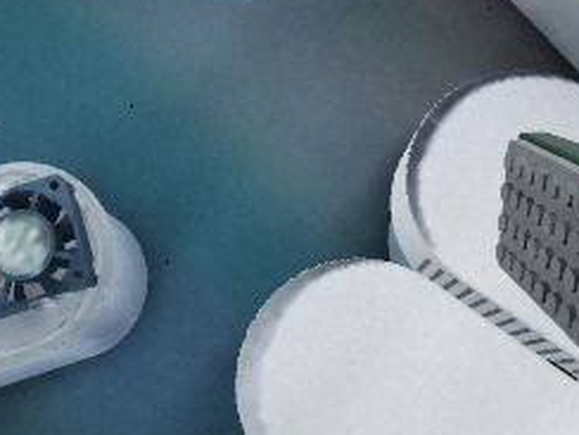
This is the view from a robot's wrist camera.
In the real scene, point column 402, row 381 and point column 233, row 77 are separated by 17 cm, point to point.
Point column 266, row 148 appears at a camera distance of 30 cm.
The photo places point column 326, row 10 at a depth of 31 cm.
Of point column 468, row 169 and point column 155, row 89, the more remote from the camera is point column 155, row 89.
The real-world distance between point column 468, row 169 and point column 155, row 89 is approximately 16 cm.
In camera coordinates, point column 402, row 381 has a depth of 19 cm.
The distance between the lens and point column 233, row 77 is 30 cm.
